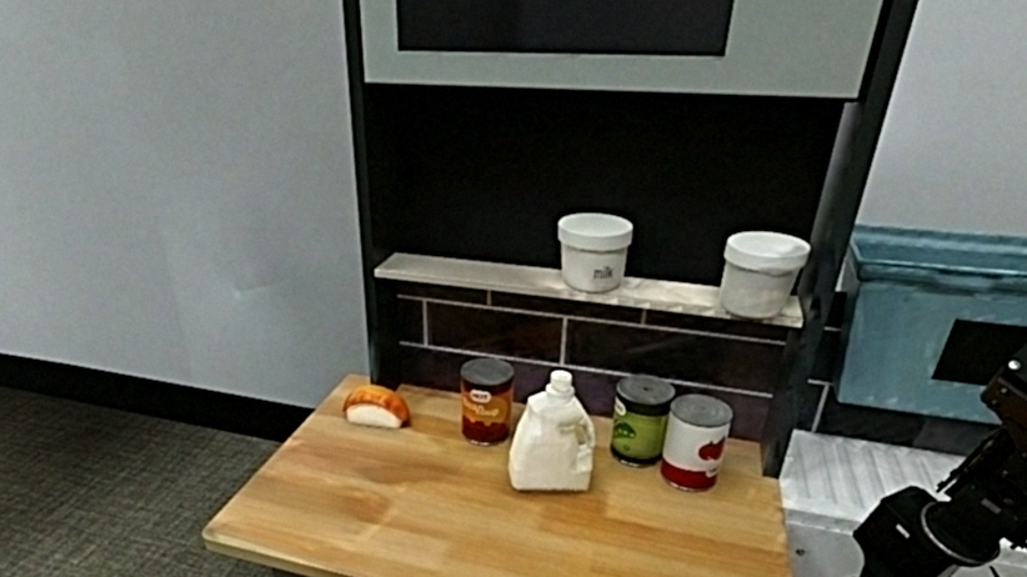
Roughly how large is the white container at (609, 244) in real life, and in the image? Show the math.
Actual size ≈ 4.7 cm
Opposite edges: (562, 253), (627, 253)
Size in the image = 627 - 562 = 65 px
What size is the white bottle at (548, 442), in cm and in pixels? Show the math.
Actual size ≈ 6.0 cm
Opposite edges: (513, 439), (594, 447)
Size in the image = √((594 - 513)² + (447 - 439)²) = 81 px
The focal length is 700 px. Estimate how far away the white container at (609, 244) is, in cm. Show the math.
Distance from the camera = focal length × actual size / size in the image = 700 × 4.7 / 65 = 50.6 cm
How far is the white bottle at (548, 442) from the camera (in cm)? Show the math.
Distance from the camera = focal length × actual size / size in the image = 700 × 6.0 / 81 = 51.9 cm
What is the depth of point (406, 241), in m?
0.610
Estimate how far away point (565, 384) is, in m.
0.493
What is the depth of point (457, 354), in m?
0.638
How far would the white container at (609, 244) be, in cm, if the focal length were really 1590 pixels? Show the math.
Distance from the camera = focal length × actual size / size in the image = 1590 × 4.7 / 65 = 115.0 cm
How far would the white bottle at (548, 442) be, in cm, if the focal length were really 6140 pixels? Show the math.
Distance from the camera = focal length × actual size / size in the image = 6140 × 6.0 / 81 = 454.8 cm
